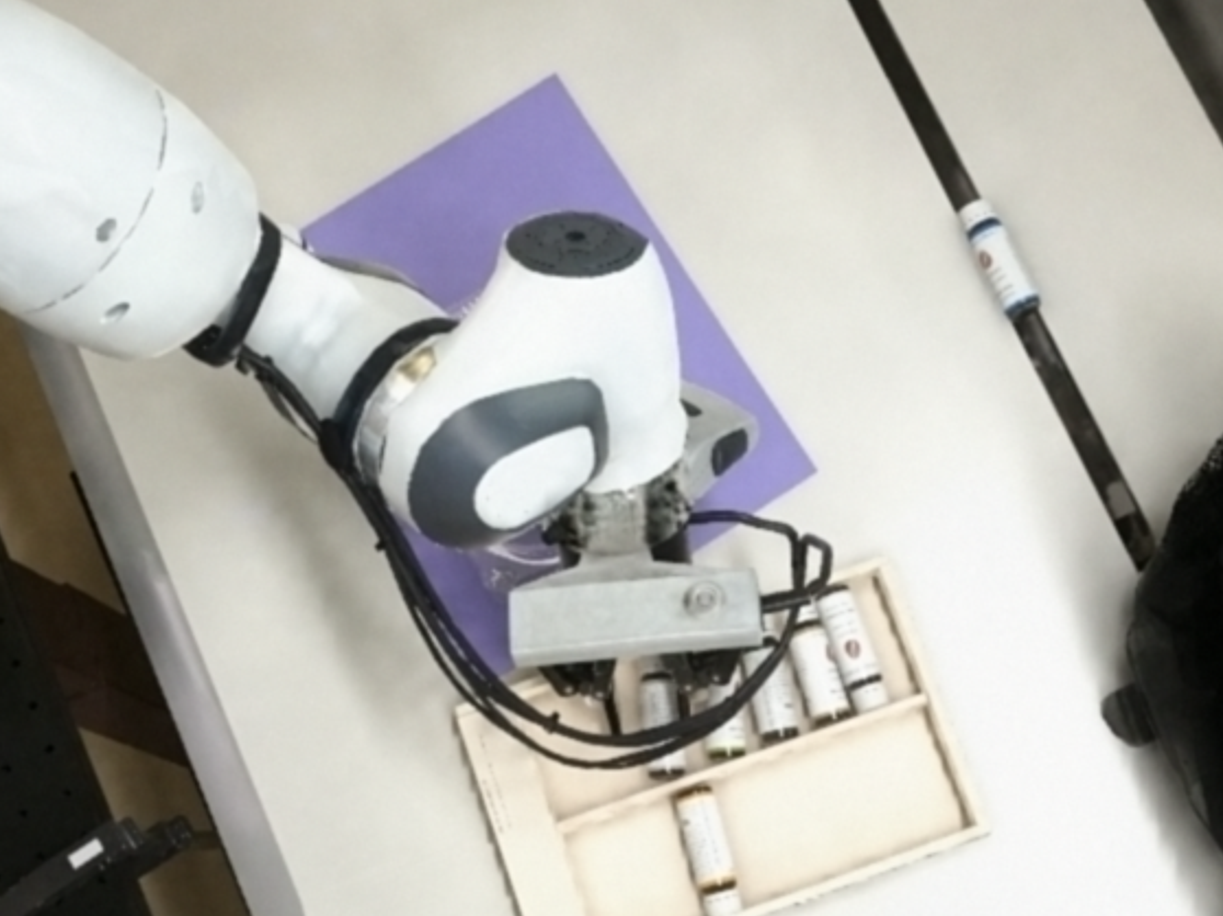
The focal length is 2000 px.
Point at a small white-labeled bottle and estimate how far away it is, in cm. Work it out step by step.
Pixel: (840, 614)
Edge pixels: (830, 589), (866, 685)
Apparent size = sqrt((866 - 830)**2 + (685 - 589)**2) = 103 px
True size ~ 6.3 cm
Distance = focal length * true size / apparent size = 2000 * 6.3 / 103 = 122.3 cm
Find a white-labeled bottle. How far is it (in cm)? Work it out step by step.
Pixel: (695, 827)
Edge pixels: (692, 789), (719, 891)
Apparent size = sqrt((719 - 692)**2 + (891 - 789)**2) = 106 px
True size ~ 6.3 cm
Distance = focal length * true size / apparent size = 2000 * 6.3 / 106 = 118.9 cm
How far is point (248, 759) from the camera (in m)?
1.27
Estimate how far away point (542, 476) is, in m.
0.97
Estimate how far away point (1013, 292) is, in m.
1.25
